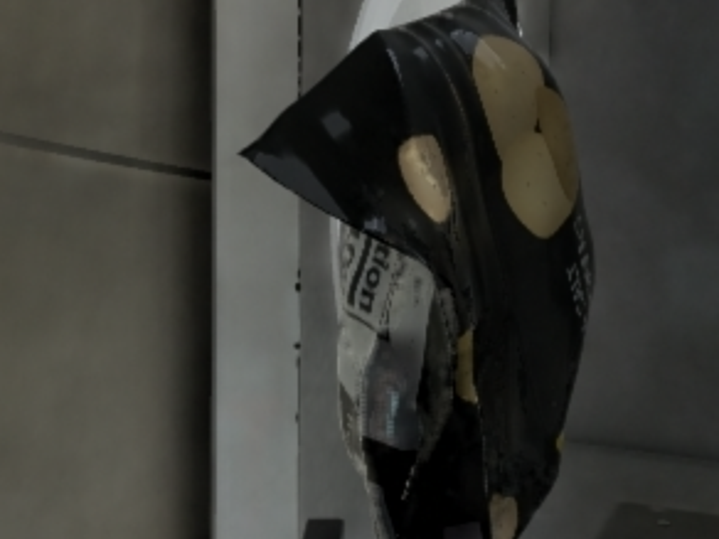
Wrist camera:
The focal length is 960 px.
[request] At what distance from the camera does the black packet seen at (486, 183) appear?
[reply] Close to 20 cm.
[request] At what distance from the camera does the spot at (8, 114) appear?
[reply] Close to 30 cm.
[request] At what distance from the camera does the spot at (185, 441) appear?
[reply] Close to 40 cm.
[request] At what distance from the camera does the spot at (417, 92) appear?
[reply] Close to 17 cm.
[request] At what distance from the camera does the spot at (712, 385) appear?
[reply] Close to 62 cm.
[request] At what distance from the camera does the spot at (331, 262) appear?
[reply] Close to 38 cm.
